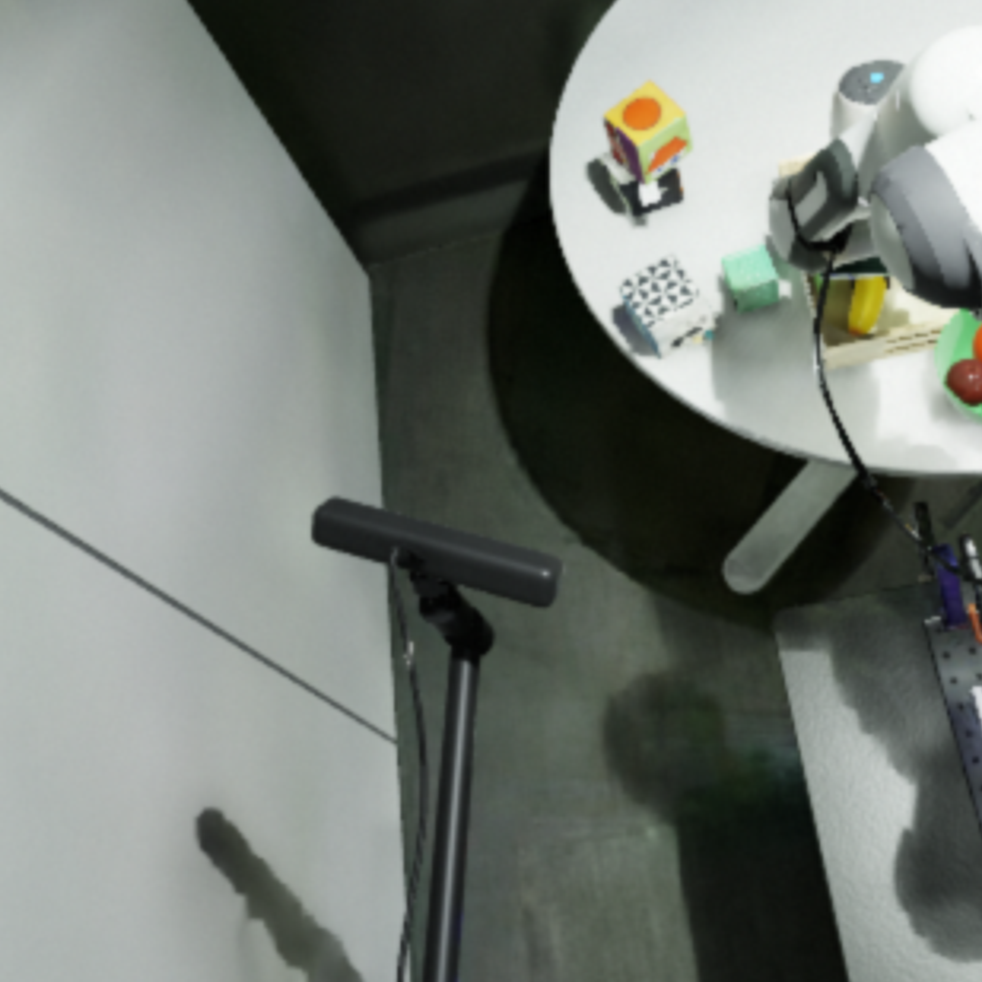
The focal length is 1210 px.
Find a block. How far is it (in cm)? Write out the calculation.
Location: (662, 141)
Opposite edges: (622, 99), (673, 167)
Apparent span = √((673 − 622)² + (167 − 99)²) = 85 px
Physical span ≈ 10.4 cm
Depth = focal length × physical span ÷ apparent span = 1210 × 10.4 ÷ 85 = 148.0 cm
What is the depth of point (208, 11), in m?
1.961
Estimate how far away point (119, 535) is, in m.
1.338
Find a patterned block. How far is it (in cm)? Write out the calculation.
Location: (672, 322)
Opposite edges: (648, 267), (686, 343)
Apparent span = √((686 − 648)² + (343 − 267)²) = 85 px
Physical span ≈ 10.4 cm
Depth = focal length × physical span ÷ apparent span = 1210 × 10.4 ÷ 85 = 148.0 cm
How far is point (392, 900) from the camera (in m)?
1.915
